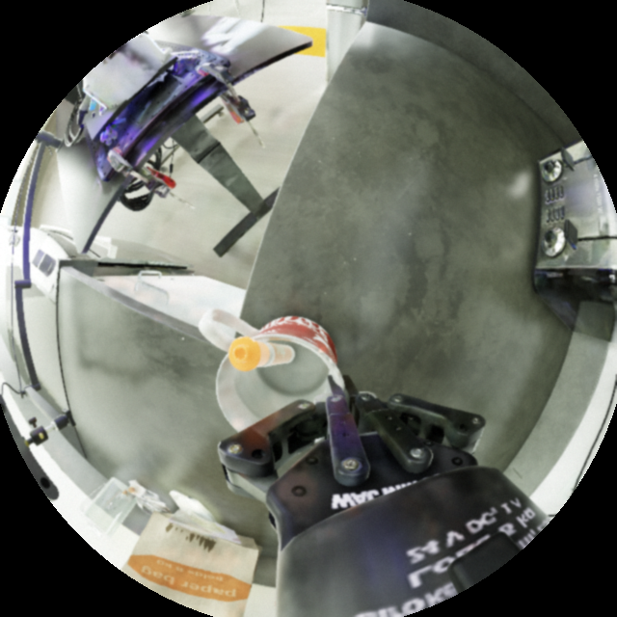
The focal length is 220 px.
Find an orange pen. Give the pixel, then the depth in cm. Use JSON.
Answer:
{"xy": [281, 353], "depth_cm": 16.1}

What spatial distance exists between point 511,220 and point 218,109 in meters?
1.548

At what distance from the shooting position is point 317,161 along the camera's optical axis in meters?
0.219

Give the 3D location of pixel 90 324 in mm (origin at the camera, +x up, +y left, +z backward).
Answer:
(-28, 391, -260)

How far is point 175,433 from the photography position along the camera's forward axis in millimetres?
273

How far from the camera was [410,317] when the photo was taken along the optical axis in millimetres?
236

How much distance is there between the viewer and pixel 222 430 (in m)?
0.266

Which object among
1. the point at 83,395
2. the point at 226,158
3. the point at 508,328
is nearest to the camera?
the point at 508,328

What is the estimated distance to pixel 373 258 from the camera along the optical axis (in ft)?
0.755

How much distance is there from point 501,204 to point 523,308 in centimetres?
15.7

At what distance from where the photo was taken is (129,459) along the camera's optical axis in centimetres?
29.8

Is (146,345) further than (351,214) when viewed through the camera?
Yes

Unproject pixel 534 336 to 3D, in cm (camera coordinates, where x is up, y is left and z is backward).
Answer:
(-4.7, -37.5, -22.9)

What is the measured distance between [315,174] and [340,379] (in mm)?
216

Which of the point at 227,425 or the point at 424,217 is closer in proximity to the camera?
the point at 424,217

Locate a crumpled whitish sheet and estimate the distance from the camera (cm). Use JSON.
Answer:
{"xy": [193, 517], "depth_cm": 28.2}

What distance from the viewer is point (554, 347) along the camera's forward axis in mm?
229

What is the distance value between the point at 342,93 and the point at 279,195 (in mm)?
188

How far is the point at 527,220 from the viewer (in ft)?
0.682
